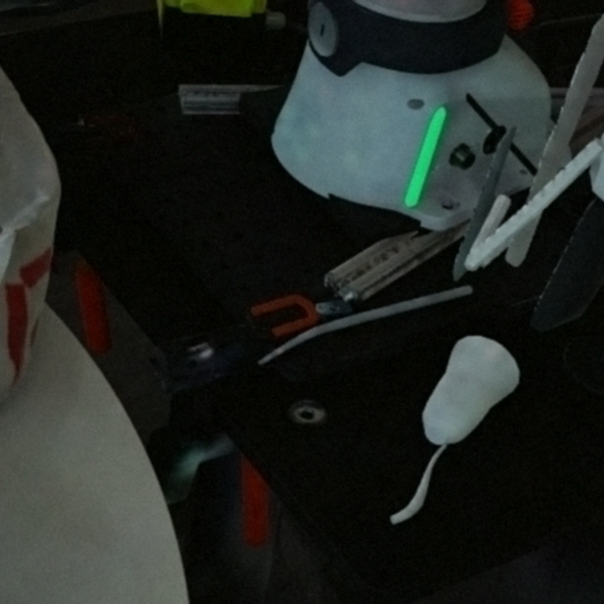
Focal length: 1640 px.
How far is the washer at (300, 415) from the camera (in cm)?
102.5
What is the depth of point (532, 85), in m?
1.146
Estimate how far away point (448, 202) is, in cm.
113.1
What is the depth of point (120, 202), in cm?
114.0
